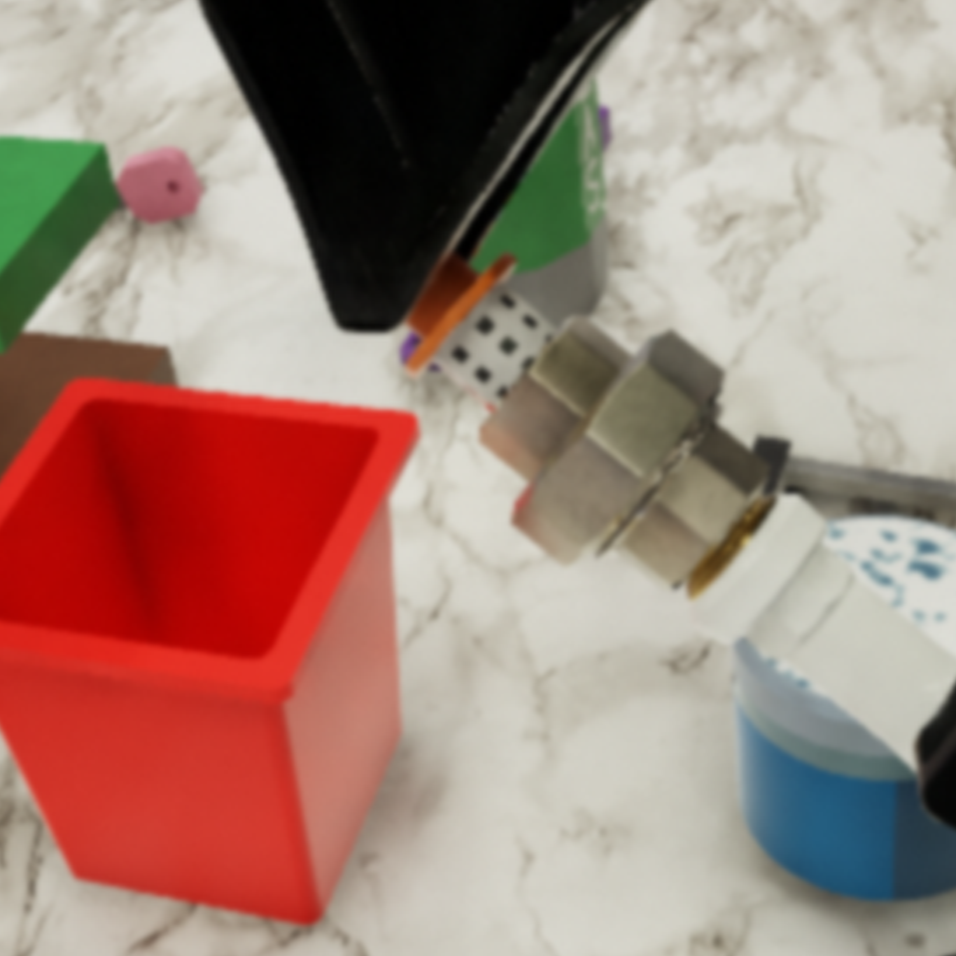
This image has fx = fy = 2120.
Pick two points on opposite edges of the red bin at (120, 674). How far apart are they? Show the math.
Physical size: about 11.9 cm
Edge pixels: (130, 888), (182, 389)
Size in pixels = sqrt((182 - 130)^2 + (888 - 389)^2) = 502 px
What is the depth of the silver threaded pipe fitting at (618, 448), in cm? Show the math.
Physical size: about 4.2 cm
Edge pixels: (522, 371), (727, 535)
Size in pixels = sqrt((727 - 522)^2 + (535 - 371)^2) = 263 px
Distance = focal length * physical size / size in pixels = 2120 * 4.2 / 263 = 33.9 cm
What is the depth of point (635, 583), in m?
0.56
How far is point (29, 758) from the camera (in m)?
0.48
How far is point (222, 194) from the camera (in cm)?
75.3
